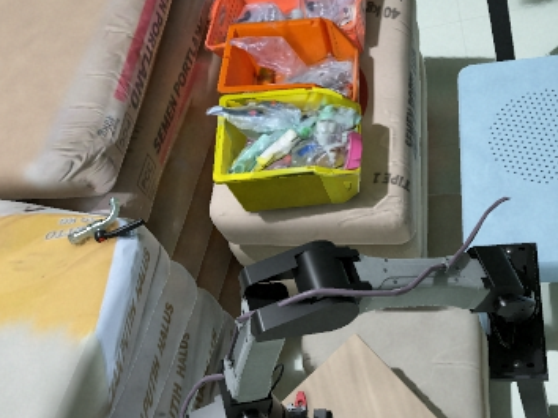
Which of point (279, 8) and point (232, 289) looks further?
point (232, 289)

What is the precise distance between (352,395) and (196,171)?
491mm

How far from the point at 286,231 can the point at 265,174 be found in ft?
0.536

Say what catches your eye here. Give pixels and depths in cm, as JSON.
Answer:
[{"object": "yellow bin", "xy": [312, 186], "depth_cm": 135.7}, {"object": "translucent plastic bag", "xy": [259, 51], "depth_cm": 148.7}]

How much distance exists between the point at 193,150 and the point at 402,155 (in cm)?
39.5

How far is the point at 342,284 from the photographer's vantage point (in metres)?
0.993

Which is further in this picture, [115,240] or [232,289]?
[232,289]

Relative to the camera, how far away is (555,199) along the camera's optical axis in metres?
1.425

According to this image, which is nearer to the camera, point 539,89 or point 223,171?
point 223,171

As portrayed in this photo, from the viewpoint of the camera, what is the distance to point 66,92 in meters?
1.400

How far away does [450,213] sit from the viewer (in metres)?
1.750

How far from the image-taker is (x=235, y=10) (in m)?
1.672

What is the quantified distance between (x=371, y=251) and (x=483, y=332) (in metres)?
0.321

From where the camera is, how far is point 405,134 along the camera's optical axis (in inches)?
57.32

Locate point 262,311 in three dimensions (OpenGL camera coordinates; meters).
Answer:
(-0.019, -0.118, -0.990)

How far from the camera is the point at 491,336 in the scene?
1.208 metres

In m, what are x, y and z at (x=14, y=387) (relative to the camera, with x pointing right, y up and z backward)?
(-0.358, -0.239, -1.188)

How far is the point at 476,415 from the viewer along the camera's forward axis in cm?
153.9
